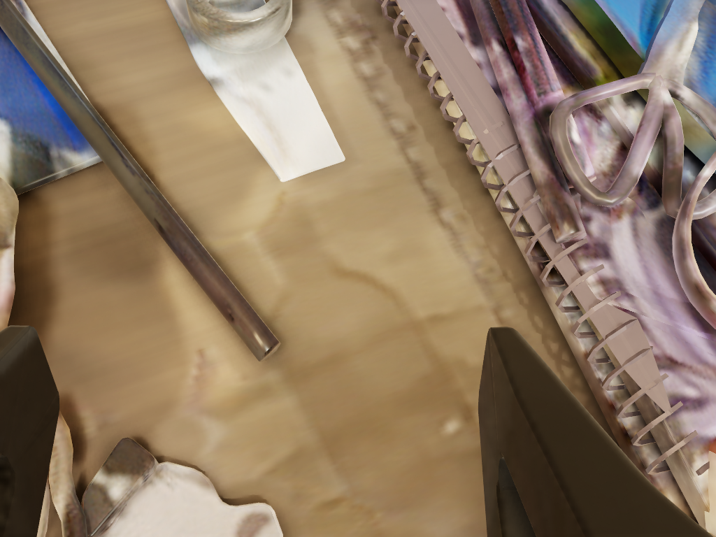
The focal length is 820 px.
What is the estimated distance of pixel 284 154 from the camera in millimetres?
263

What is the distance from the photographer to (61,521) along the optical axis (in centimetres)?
20.1

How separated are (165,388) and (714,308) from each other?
14.4cm

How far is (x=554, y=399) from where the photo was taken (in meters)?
0.078

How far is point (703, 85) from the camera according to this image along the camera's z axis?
231 millimetres

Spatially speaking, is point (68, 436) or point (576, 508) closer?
point (576, 508)

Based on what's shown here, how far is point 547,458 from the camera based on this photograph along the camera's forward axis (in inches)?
2.71

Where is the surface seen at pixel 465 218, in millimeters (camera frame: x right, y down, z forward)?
(34, -16, 261)

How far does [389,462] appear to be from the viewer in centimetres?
22.5

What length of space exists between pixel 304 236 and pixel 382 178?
0.033 metres

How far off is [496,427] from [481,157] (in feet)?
0.594

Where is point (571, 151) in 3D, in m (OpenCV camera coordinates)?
(0.059, -0.032, 0.228)

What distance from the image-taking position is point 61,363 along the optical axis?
0.228m

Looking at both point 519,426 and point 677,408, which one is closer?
point 519,426

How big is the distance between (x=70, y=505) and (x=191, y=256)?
7.3 cm

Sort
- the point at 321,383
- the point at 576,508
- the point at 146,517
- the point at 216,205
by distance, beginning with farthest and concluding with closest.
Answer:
1. the point at 216,205
2. the point at 321,383
3. the point at 146,517
4. the point at 576,508

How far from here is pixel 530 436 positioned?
74 millimetres
